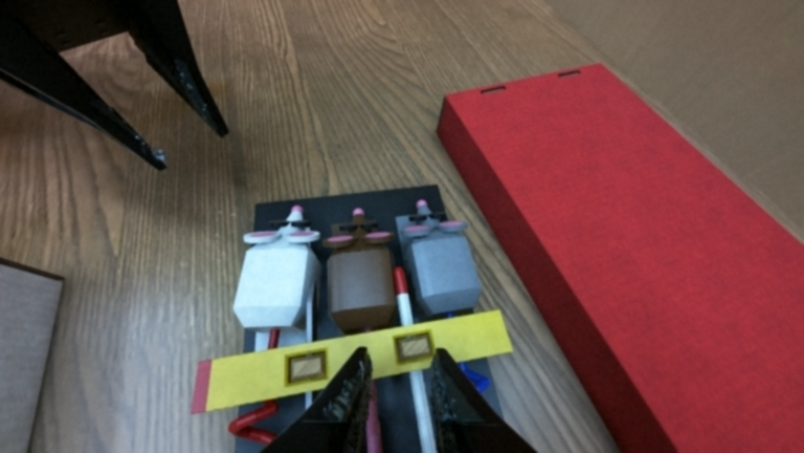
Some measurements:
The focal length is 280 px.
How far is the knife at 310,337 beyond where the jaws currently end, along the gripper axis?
3.8 cm.
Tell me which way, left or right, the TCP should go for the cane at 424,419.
Right.
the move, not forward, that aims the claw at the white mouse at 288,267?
Left: 6.3 cm, then up: 0.1 cm.
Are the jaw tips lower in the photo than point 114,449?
Nope.
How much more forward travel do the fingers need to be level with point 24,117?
19.4 cm.
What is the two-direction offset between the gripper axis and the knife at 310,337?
Left: 4.5 cm, then down: 2.3 cm.
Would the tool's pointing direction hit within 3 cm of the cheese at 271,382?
Nope.
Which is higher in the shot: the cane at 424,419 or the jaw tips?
The jaw tips.
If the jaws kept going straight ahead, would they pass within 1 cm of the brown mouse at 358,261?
Nope.
